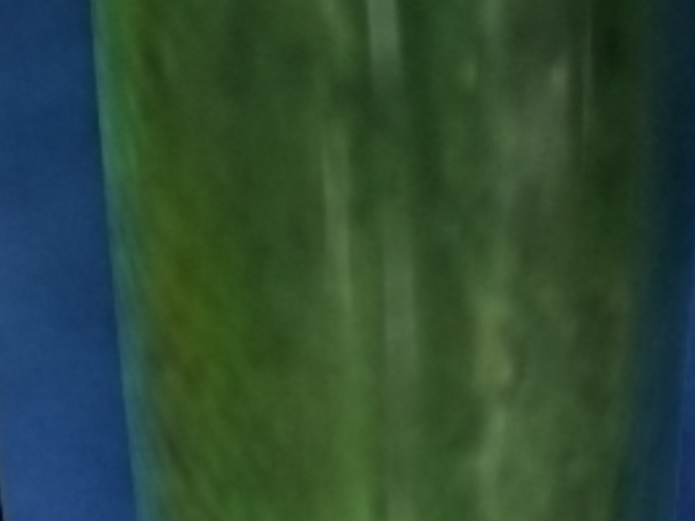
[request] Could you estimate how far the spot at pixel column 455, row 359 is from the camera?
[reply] 5.0 inches from the camera.
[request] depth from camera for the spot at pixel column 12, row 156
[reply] I'd estimate 7.1 inches.
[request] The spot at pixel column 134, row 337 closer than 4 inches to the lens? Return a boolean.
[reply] false
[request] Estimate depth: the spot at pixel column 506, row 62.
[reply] I'd estimate 4.5 inches.
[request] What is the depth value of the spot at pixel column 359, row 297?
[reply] Its depth is about 4.8 inches.
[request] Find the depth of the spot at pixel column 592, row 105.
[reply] Looks like 4.7 inches.
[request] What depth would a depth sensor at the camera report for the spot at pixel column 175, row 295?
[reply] Estimated at 5.2 inches.
